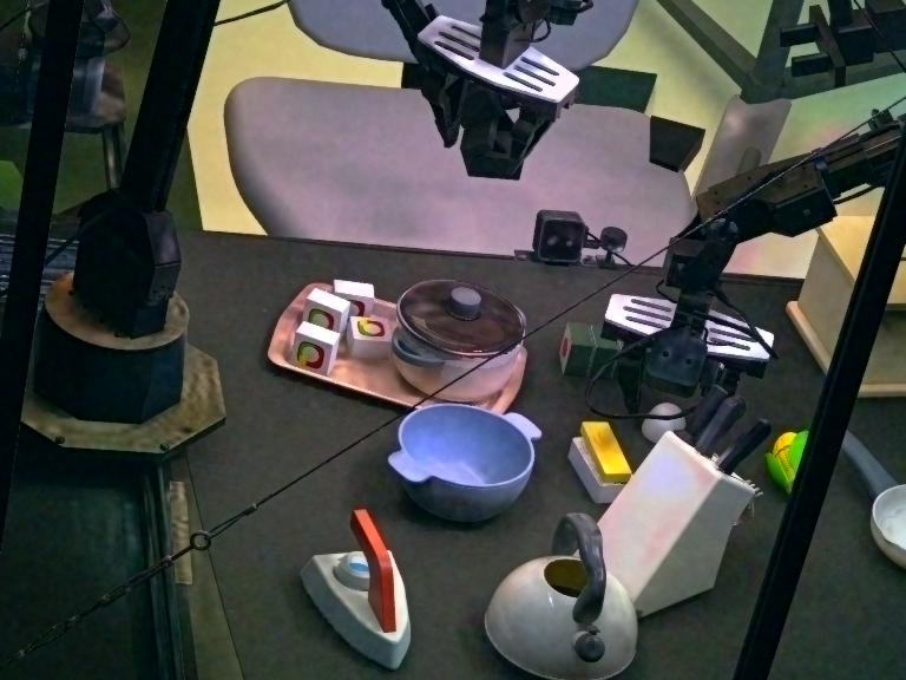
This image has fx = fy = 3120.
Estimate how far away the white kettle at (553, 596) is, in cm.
255.1
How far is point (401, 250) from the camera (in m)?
3.038
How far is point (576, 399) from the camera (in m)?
2.881
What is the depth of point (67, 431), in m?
2.616
